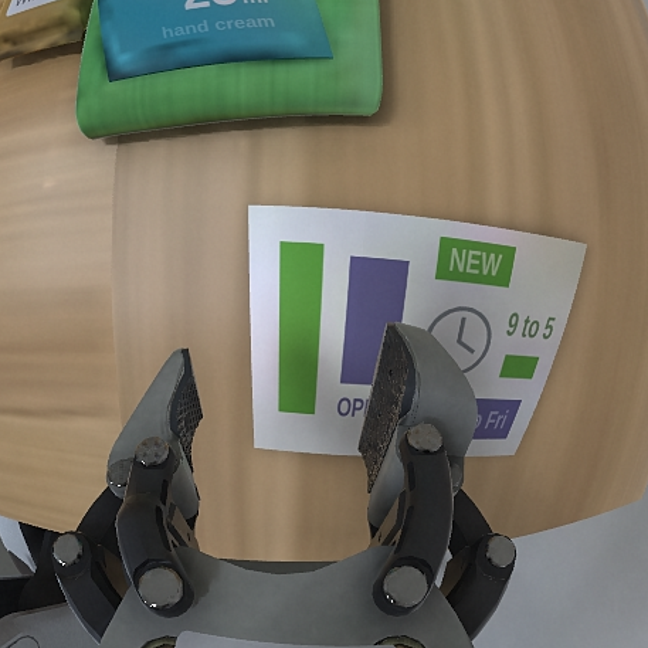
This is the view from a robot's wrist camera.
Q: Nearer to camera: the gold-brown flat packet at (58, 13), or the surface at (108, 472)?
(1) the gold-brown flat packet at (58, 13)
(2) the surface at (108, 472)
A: 2
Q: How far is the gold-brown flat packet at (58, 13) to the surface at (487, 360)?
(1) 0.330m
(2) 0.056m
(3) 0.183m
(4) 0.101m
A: 1
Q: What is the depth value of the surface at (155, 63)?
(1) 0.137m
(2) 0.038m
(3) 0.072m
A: 1
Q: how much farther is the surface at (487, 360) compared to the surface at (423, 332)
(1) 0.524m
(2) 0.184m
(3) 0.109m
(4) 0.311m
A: 3
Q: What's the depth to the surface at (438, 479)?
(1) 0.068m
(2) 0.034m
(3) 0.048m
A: 1
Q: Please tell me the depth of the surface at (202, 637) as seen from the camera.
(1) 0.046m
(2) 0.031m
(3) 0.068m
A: 1
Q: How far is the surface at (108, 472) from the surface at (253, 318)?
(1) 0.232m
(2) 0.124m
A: 2
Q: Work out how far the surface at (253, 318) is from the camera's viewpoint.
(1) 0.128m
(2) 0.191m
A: 2
